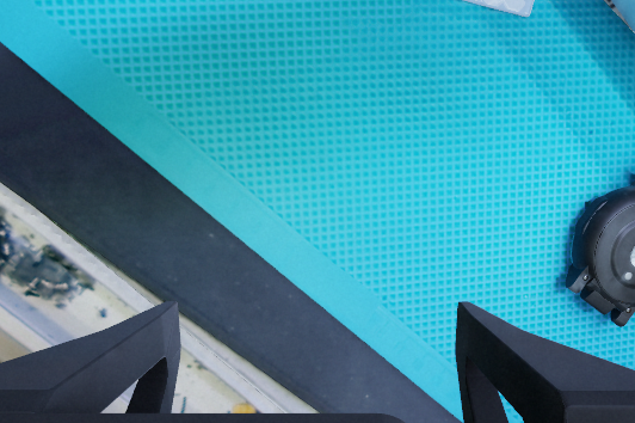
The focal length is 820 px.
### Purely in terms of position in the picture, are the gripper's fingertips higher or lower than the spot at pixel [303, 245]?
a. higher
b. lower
b

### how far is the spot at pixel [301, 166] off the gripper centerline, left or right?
Left 0.3 in.

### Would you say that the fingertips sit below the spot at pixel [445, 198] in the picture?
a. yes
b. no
a

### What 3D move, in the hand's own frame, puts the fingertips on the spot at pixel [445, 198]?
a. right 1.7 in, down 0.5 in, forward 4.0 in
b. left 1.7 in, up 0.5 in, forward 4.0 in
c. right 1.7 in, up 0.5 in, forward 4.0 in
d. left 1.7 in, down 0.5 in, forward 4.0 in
a

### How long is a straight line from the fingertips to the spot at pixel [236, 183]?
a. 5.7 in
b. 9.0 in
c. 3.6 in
c

